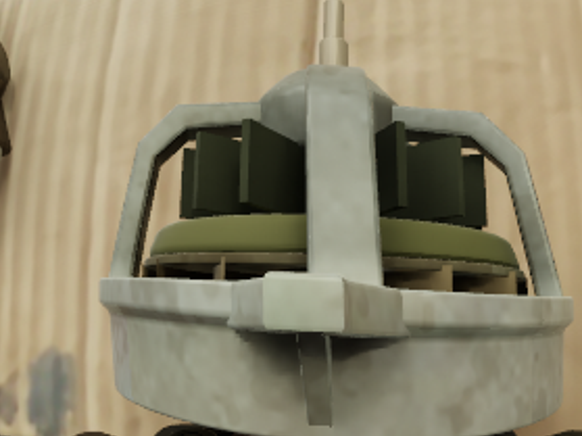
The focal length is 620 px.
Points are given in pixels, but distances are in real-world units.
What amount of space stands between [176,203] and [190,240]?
0.326ft

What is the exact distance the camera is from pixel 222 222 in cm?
10.9

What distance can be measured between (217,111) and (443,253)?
0.06 meters

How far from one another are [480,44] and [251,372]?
15.7cm

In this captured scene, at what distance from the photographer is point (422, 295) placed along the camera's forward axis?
8.7 cm

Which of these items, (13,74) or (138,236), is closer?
(138,236)

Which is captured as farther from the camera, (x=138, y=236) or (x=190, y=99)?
(x=190, y=99)

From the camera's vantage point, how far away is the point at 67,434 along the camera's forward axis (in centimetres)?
20.1

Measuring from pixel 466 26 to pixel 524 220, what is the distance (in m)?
0.11

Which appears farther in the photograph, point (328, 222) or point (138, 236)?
point (138, 236)

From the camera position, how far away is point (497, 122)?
0.20m

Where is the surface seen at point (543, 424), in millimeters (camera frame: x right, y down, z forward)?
(79, 67, 178)

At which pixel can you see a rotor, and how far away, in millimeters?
(318,357), 80 millimeters

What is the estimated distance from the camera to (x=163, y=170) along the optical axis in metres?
0.21

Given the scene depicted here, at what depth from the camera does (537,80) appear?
0.20m

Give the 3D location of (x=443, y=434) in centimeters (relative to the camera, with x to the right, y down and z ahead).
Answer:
(2.2, 3.3, 8.7)

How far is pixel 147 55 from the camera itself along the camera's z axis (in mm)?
220

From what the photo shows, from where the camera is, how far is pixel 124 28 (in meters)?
0.22
